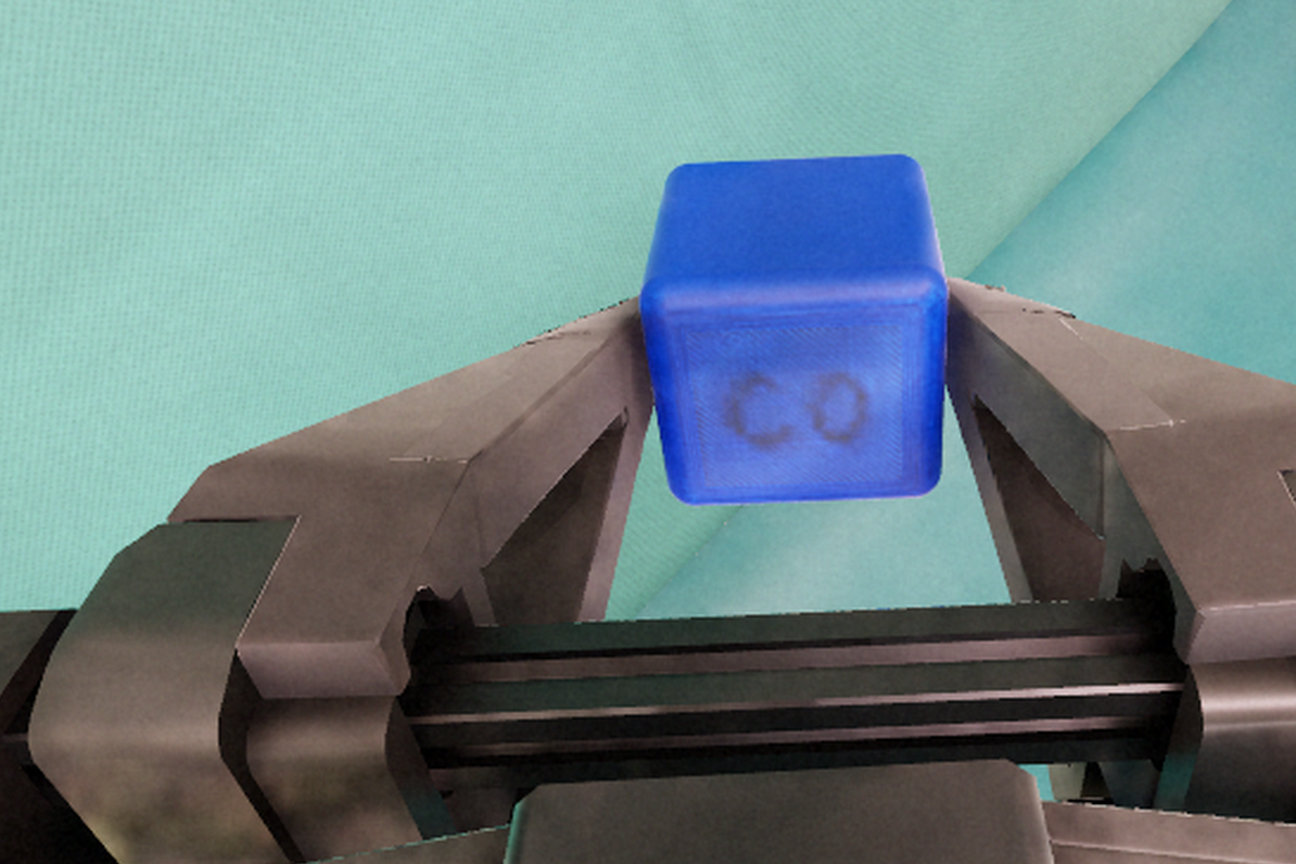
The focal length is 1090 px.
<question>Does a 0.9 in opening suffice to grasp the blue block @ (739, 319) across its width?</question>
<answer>no</answer>
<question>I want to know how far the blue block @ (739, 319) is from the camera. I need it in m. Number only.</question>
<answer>0.141</answer>
